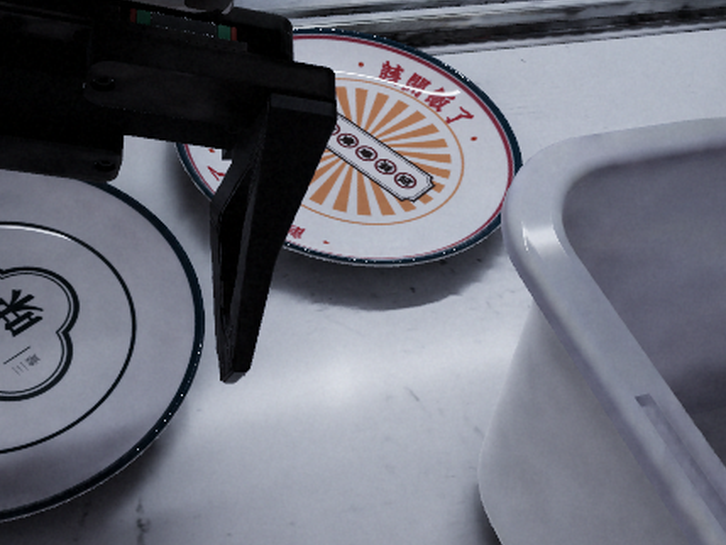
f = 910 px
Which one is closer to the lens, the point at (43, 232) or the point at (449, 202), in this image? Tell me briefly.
Closer: the point at (43, 232)
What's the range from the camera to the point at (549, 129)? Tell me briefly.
The depth is 53.2 cm.
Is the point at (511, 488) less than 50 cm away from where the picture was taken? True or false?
true
